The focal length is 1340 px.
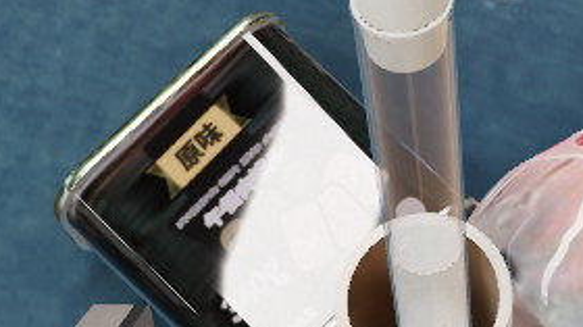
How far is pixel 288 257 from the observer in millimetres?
399

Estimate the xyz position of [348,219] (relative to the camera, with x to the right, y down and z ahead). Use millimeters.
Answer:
(17, 17, 401)

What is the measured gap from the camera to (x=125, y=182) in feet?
1.353

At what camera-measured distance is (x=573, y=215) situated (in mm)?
373

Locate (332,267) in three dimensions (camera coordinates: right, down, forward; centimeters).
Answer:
(1.2, 3.1, 39.6)

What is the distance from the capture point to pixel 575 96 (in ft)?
1.508

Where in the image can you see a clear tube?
(432, 136)

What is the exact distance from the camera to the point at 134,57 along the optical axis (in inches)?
19.22

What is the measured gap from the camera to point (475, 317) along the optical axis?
1.301 feet

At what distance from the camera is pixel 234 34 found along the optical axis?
1.395 ft

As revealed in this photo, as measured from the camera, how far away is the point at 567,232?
0.372 m

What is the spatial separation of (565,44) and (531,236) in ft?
0.378
